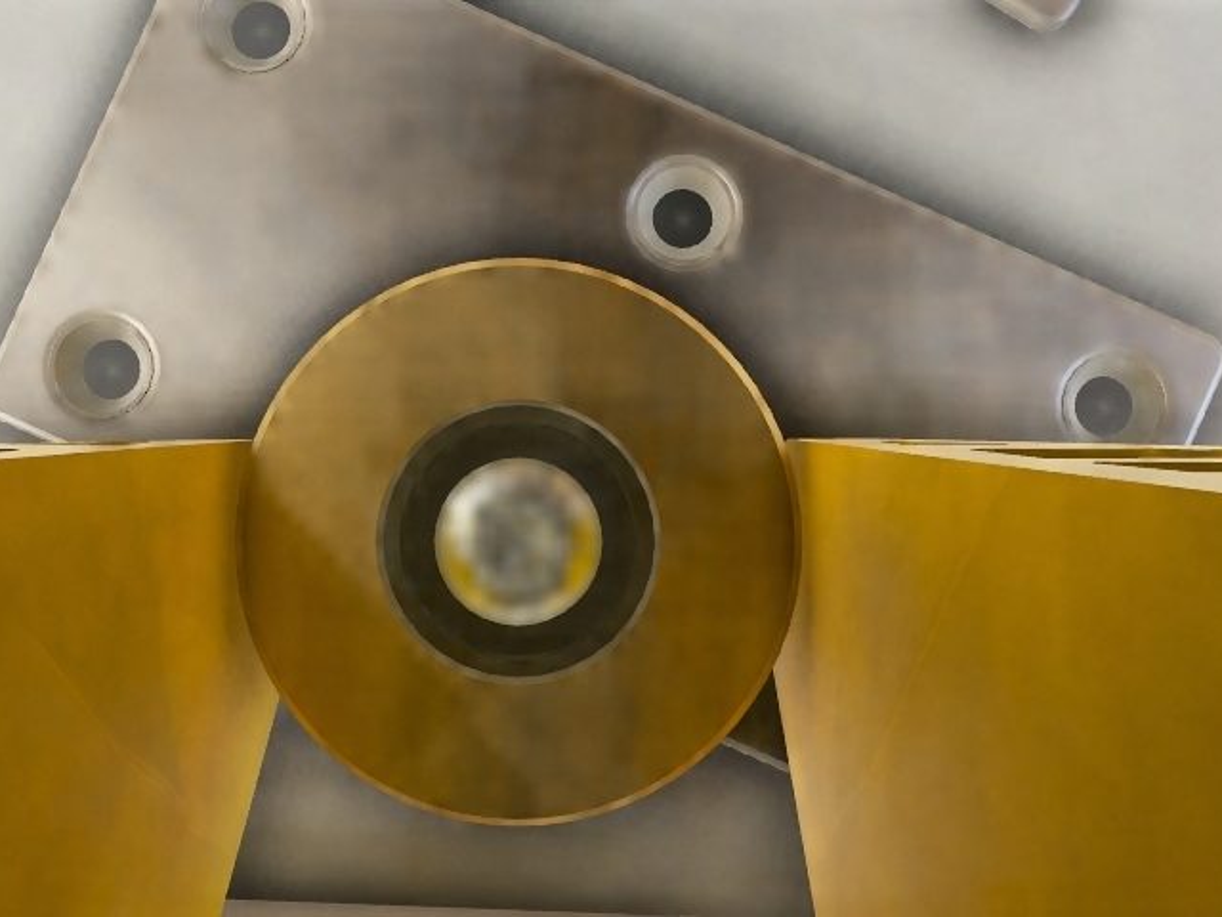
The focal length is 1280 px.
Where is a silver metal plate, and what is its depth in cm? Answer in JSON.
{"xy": [273, 245], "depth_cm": 8.2}
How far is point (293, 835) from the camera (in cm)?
9.1
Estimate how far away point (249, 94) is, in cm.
8.2
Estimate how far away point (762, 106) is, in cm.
9.0
